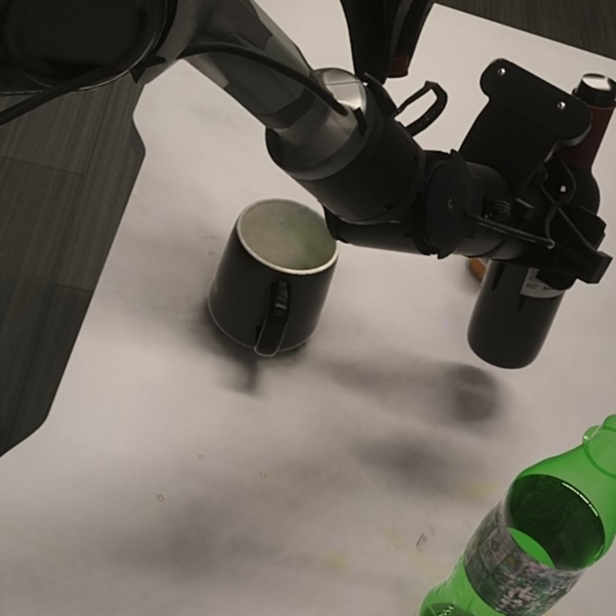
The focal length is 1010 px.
**Tell me if the black mug at (277, 237) is farther away than point (428, 219).**
yes

**Tell me if point (100, 249) is farther away than point (160, 475).**
yes

**Tell me if point (25, 213) is farther away than point (281, 418).**
yes

**Tell me if point (465, 230) is farther away than point (33, 287).**
no

**Kindly provide the distance between the black mug at (277, 237) and point (100, 249). Reply in plain English.**
The distance is about 43.4 inches.

**What is the distance between point (160, 475) and point (25, 213), measured point to point? Reply in plain English.**
Best guess: 50.5 inches.

**Distance, point (428, 219) to point (465, 230)? Reply in plain English.**
That's roughly 1.8 inches.

**distance from point (281, 418) to point (33, 287)? Reply in plain English.**
Around 43.6 inches, point to point.

